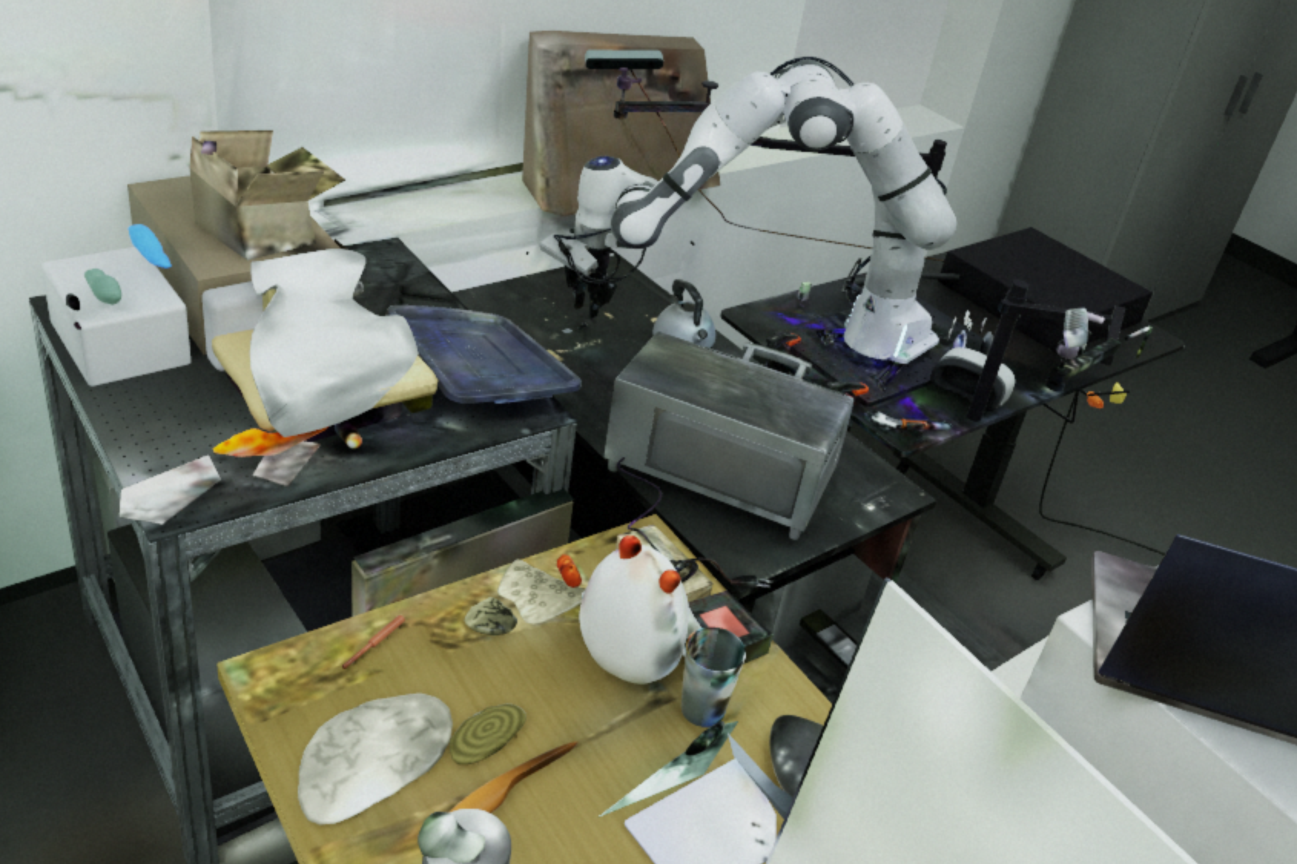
Q1. To pick up the grey mini oven located at x=731, y=422, how wide is it across? Round it. Reply in plain English.
A1. Best guess: 0.3 m.

Q2. How far back from the lens is the open carton located at x=263, y=200? Round it. Reply in plain English.
A2. About 2.1 m from the camera.

Q3. What's the physical length of the grey mini oven located at x=731, y=422? Round it. Reply in plain English.
A3. Roughly 0.4 m.

Q4. How far is the white egg-shaped toy located at x=617, y=614 from me, looking through this camera? Round it. Reply in plain English.
A4. 1.7 m from the camera.

